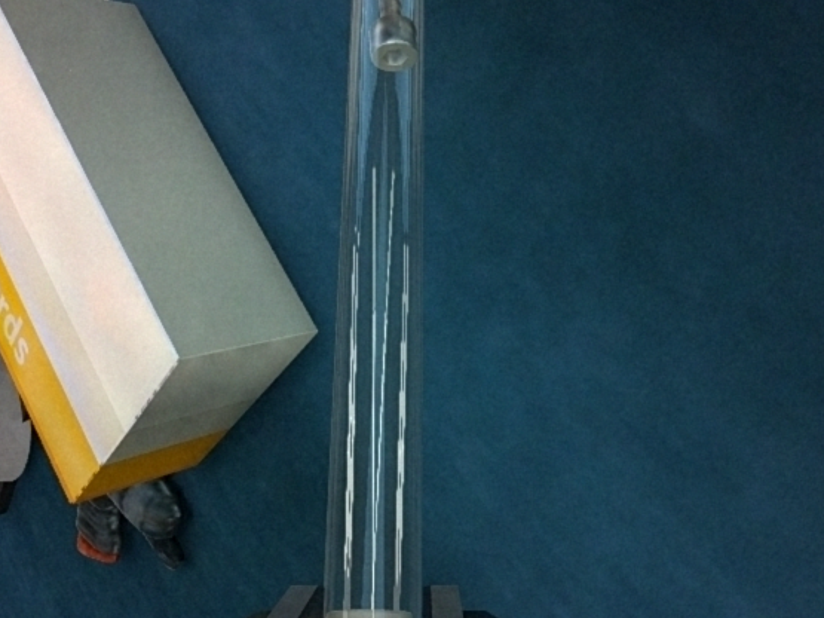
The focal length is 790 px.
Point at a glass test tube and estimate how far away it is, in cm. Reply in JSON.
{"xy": [377, 162], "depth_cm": 17.0}
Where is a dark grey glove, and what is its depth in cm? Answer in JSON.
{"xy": [97, 525], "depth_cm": 48.2}
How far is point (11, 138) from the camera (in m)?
0.344
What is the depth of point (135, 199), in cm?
32.0
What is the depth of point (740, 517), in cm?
23.9
